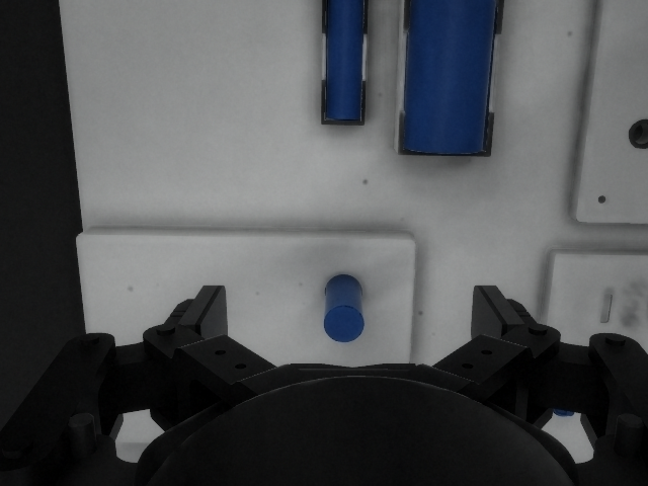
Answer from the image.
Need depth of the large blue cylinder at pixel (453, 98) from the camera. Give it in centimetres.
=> Maybe 23cm.
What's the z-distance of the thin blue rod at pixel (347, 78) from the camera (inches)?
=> 10in or so.
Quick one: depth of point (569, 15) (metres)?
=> It's roughly 0.25m from the lens.
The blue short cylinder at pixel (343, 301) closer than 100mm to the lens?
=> no
